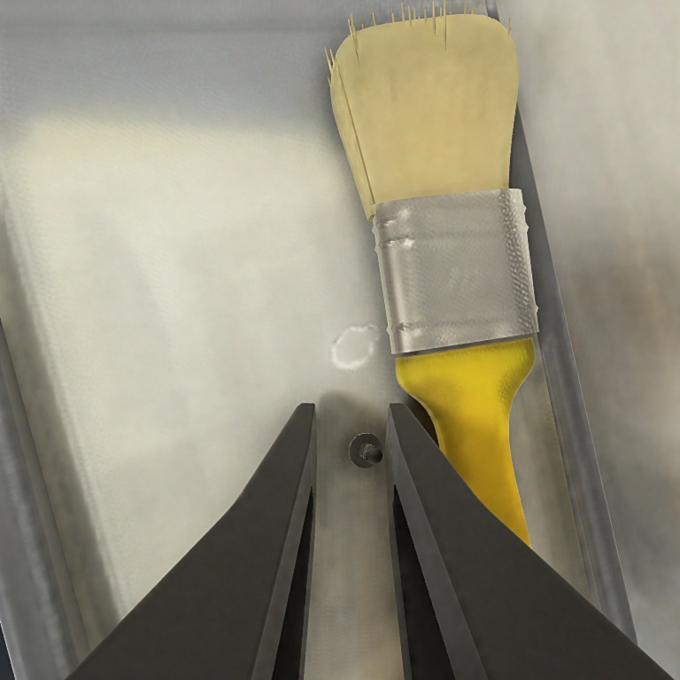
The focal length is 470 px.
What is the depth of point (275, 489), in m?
0.061
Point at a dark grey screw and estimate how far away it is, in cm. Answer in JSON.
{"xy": [369, 444], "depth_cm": 10.0}
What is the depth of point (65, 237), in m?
0.088
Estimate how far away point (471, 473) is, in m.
0.097
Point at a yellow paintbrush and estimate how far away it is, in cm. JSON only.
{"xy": [442, 265], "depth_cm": 9.6}
